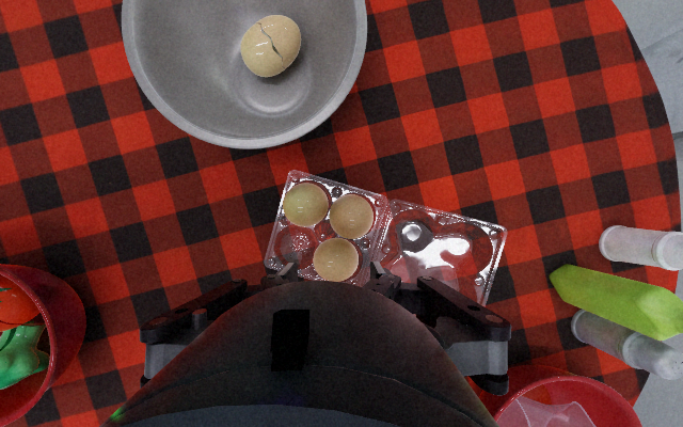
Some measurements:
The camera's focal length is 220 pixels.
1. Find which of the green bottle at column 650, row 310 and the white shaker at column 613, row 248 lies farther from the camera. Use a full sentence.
Between the white shaker at column 613, row 248 and the green bottle at column 650, row 310, the one that lies farther from the camera is the white shaker.
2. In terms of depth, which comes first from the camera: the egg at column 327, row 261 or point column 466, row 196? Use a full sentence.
Looking at the egg at column 327, row 261 and point column 466, row 196, the camera sits closer to the egg at column 327, row 261.
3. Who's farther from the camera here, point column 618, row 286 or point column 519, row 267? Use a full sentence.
In this photo, of point column 618, row 286 and point column 519, row 267, the more distant one is point column 519, row 267.
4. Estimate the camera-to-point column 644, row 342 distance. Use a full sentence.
The estimated depth of point column 644, row 342 from the camera is 21.4 cm.
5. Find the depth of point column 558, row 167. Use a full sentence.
The depth of point column 558, row 167 is 26.3 cm.
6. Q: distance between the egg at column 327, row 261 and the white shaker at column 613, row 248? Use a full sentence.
The direct distance between the egg at column 327, row 261 and the white shaker at column 613, row 248 works out to 32.7 cm.
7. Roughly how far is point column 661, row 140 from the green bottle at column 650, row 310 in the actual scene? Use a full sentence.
The straight-line distance between point column 661, row 140 and the green bottle at column 650, row 310 is 22.3 cm.
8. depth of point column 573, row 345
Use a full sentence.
Point column 573, row 345 sits 27.1 cm from the camera.
